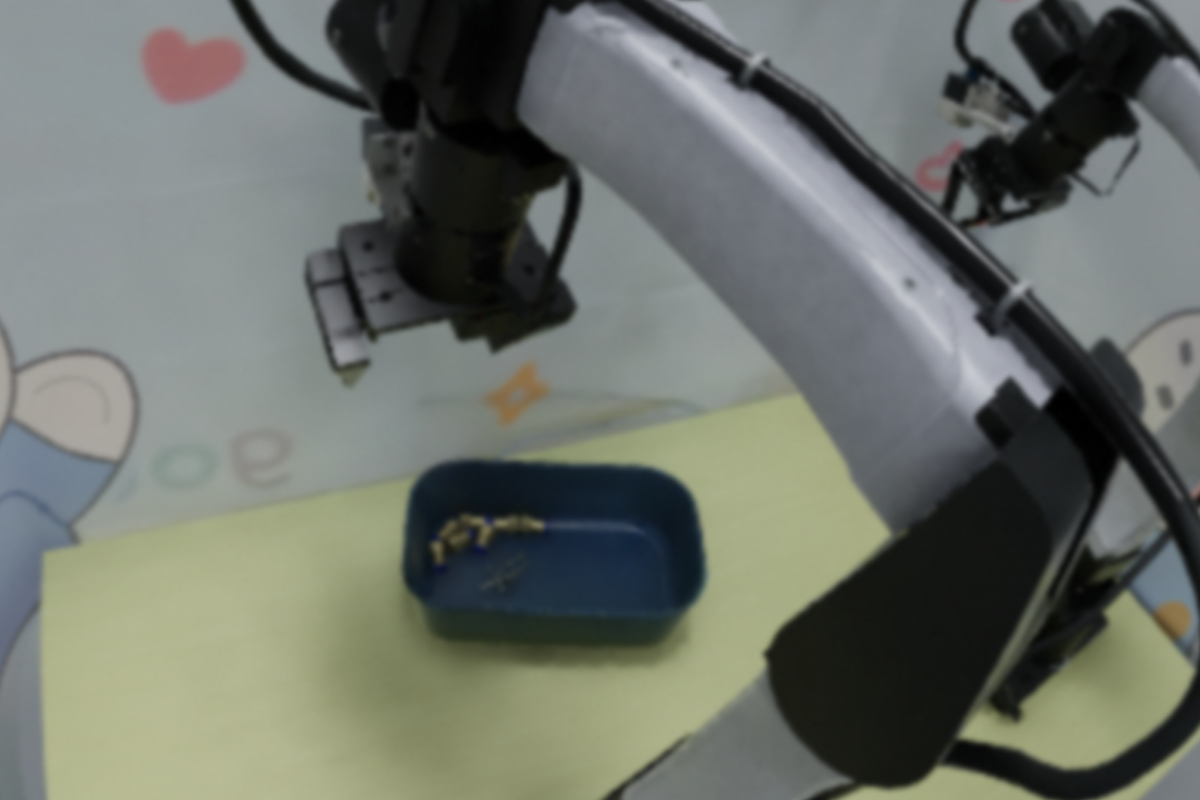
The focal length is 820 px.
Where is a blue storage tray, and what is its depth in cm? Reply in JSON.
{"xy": [643, 586], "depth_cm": 71.6}
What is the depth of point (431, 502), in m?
0.737
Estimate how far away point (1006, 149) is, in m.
0.598
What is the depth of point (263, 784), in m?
0.546
